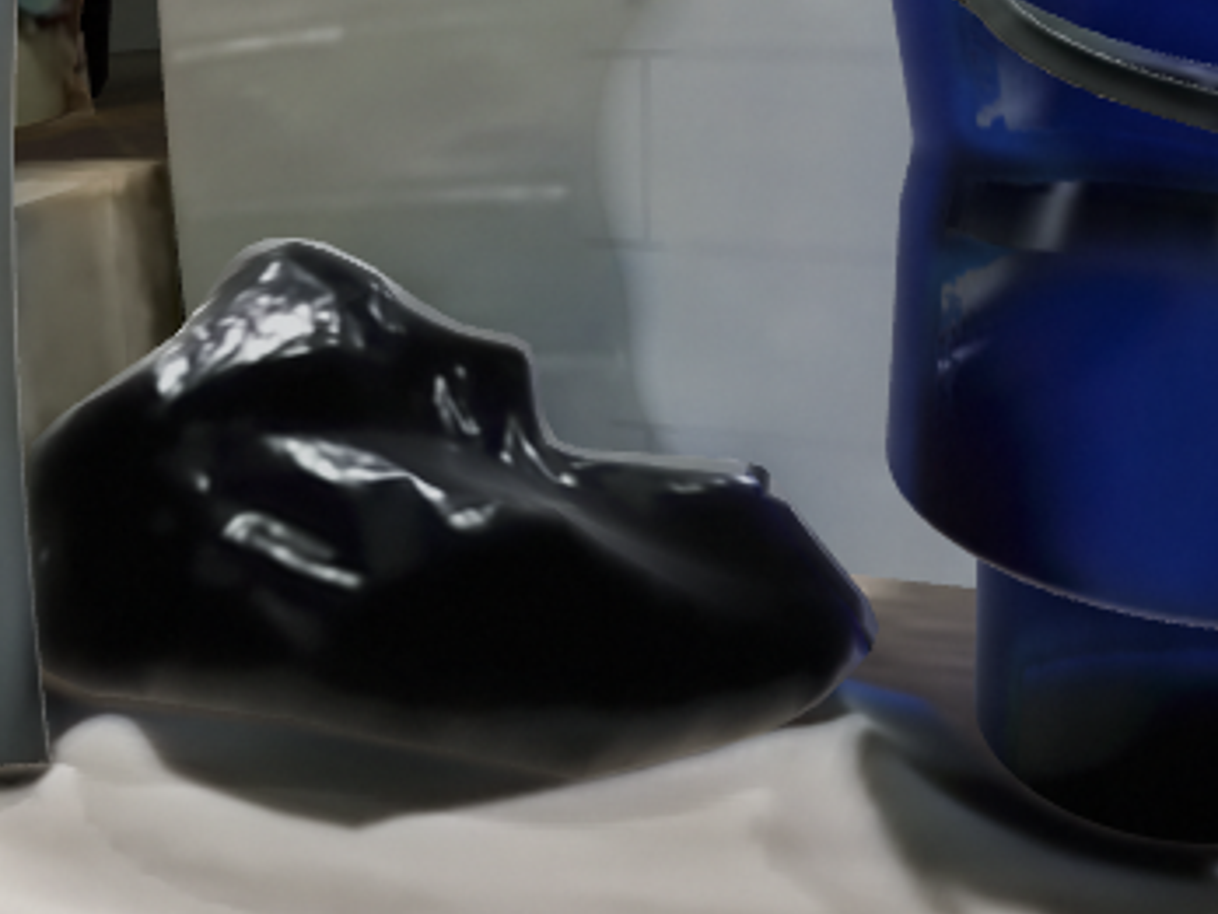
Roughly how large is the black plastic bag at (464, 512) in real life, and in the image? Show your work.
Actual size ≈ 27.6 cm
Endpoints: (35, 439), (853, 580)
Size in the image = sqrt((853 - 35)^2 + (580 - 439)^2) = 830 px
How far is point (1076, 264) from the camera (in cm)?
30.1
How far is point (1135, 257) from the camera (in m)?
0.291
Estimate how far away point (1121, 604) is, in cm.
31.4
